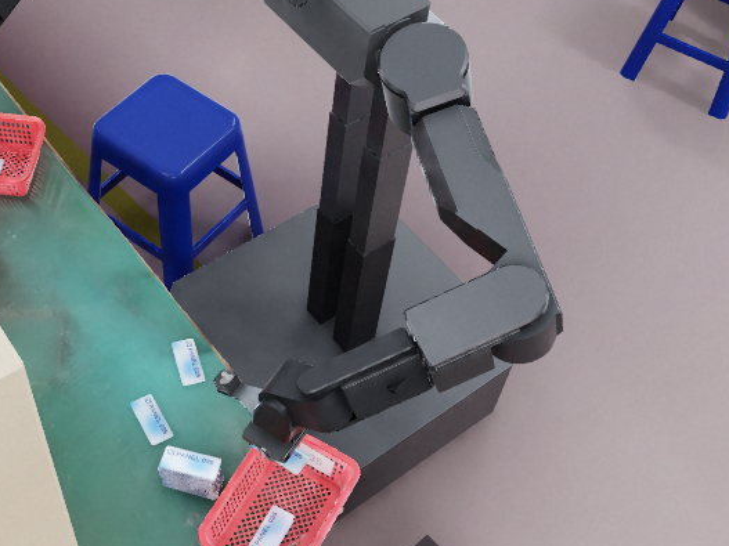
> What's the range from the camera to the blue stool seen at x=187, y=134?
2.38 m
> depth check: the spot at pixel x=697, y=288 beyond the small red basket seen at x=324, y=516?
yes
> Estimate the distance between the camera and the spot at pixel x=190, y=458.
1.52 m
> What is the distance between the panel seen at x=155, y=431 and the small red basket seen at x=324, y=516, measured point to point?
0.29 m
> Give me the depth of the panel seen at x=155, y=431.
1.60 m
